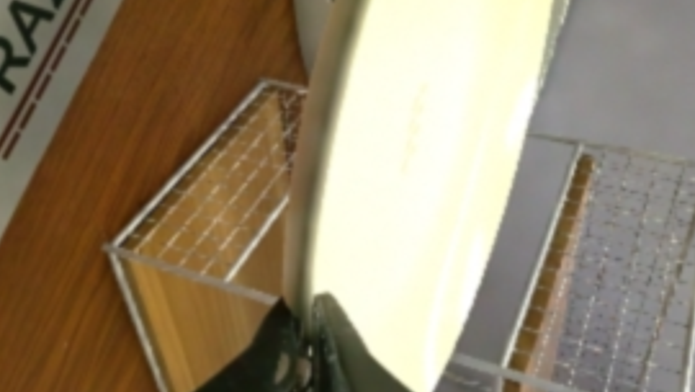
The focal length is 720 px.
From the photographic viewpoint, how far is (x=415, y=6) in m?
0.189

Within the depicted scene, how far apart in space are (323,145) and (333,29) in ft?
0.069

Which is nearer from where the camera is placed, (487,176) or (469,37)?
(469,37)

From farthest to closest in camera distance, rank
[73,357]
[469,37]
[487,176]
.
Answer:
[73,357]
[487,176]
[469,37]

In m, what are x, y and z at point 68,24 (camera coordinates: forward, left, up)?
(0.224, 0.089, 0.054)

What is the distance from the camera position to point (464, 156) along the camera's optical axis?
278 mm

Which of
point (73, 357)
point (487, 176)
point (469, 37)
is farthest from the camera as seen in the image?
point (73, 357)

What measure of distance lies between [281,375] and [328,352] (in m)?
0.012

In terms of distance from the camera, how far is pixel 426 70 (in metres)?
0.211

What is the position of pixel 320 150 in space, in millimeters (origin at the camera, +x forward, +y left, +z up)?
(119, 5, 7)

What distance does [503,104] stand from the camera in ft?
0.942

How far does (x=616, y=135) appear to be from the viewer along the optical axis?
0.780m

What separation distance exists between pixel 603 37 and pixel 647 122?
11.5cm

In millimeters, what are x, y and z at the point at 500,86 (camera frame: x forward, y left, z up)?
(282, -58, 42)

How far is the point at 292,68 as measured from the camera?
0.611 metres

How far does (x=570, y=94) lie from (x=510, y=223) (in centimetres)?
16.3

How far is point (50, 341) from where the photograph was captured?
405 millimetres

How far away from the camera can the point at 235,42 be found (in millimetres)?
516

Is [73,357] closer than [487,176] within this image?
No

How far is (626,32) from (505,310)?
343mm

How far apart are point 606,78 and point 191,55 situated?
20.14 inches

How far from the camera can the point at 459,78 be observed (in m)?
0.248
